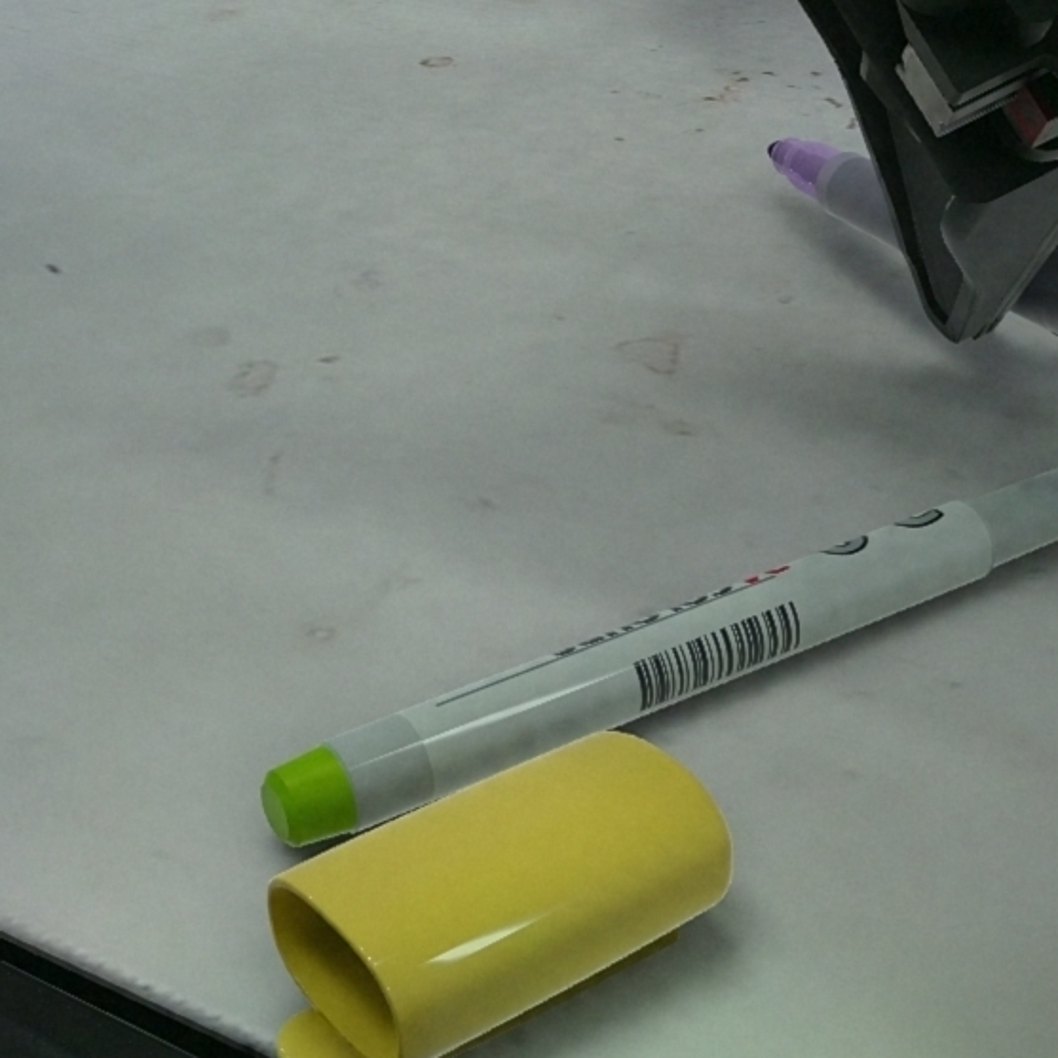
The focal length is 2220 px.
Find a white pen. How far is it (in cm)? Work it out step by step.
Pixel: (692, 654)
Endpoints: (711, 592), (744, 674)
Span in pixels = √((744 − 711)² + (674 − 592)²) = 88 px
Actual span ≈ 1.0 cm
Distance = focal length × actual span / span in pixels = 2220 × 1.0 / 88 = 25.2 cm
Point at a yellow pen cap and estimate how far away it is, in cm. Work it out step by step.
Pixel: (622, 840)
Endpoints: (303, 995), (715, 802)
Span in pixels = √((715 − 303)² + (995 − 802)²) = 455 px
Actual span ≈ 4.3 cm
Distance = focal length × actual span / span in pixels = 2220 × 4.3 / 455 = 21.0 cm
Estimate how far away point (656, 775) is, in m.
0.216
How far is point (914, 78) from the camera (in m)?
0.238
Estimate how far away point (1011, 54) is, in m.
0.232
